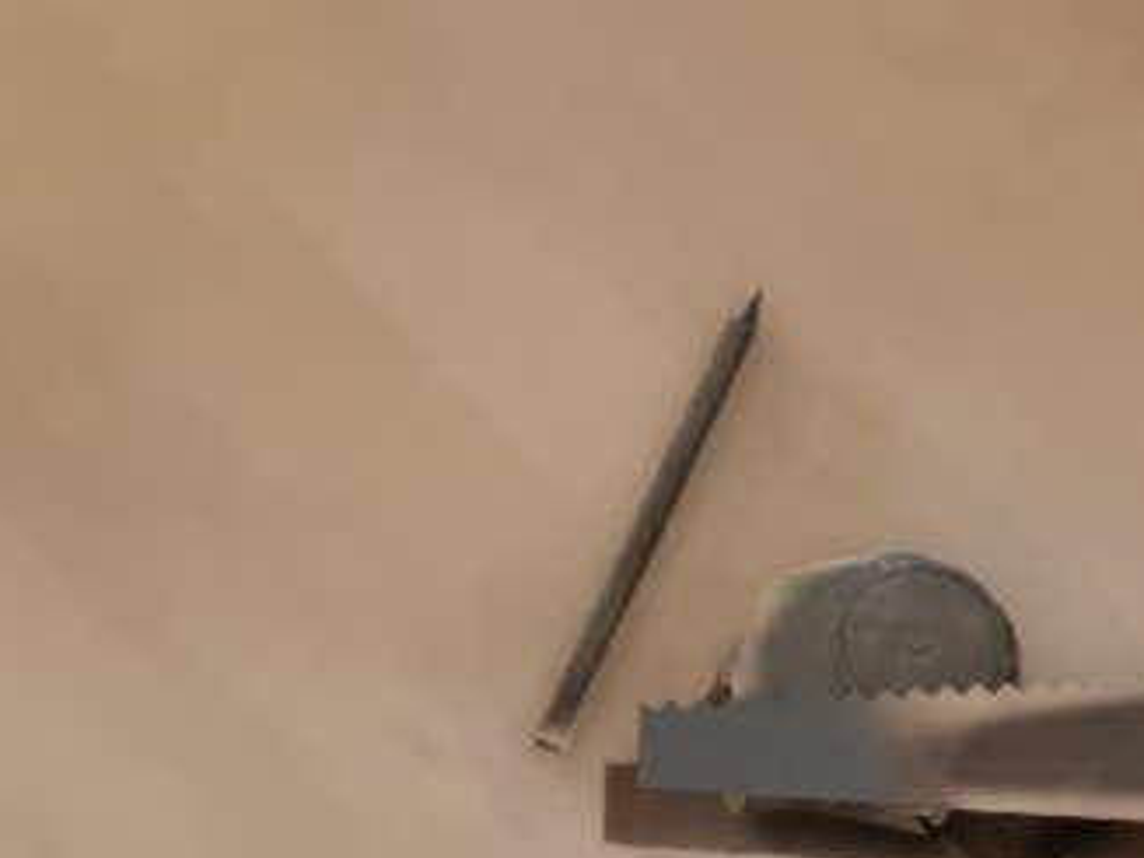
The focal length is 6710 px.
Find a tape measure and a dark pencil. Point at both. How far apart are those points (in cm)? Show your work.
Tape measure: pixel (935, 604), depth ≈ 166.3 cm
Dark pencil: pixel (694, 429), depth ≈ 170.7 cm
Offset across the image ≈ 7.8 cm
Depth offset = 170.7 - 166.3 = 4.4 cm
Total distance = √(offset across the image² + depth offset²) = √(7.8² + 4.4²) = 9.0 cm
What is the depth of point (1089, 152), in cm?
174.5
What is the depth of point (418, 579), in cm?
169.9
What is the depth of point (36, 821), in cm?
167.4
